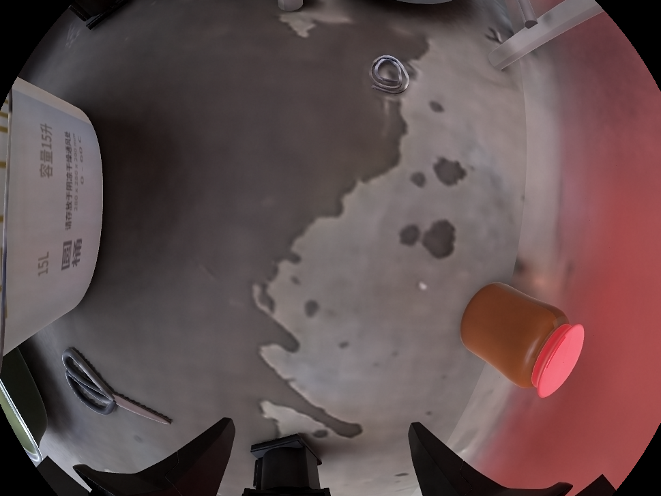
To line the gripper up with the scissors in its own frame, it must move 87 mm down.
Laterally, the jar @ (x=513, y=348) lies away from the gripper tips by 154 mm to the right.
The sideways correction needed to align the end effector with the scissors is 288 mm to the left.
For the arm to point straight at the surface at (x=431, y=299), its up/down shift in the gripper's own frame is 21 mm up.
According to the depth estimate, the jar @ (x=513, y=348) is 161 mm from the camera.
